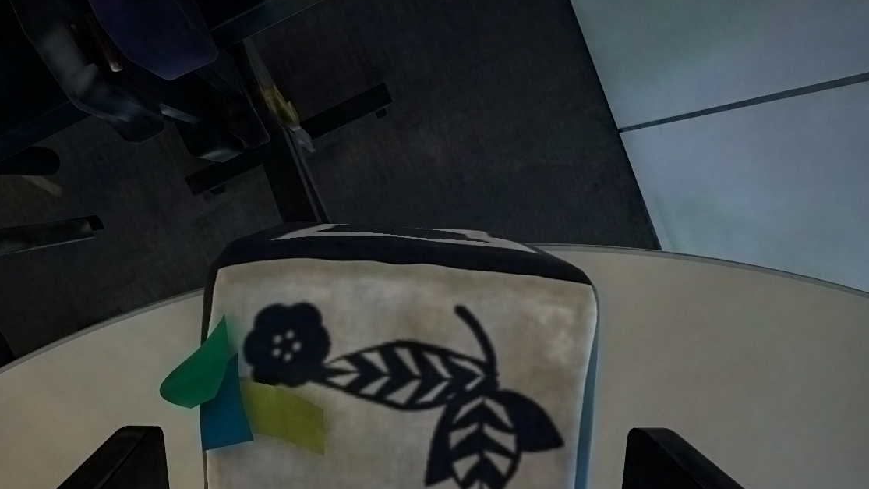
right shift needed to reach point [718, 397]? yes
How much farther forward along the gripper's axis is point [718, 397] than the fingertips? 7.1 centimeters in the pointing direction.
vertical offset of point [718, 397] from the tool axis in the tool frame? You'd move 3.0 centimeters down.
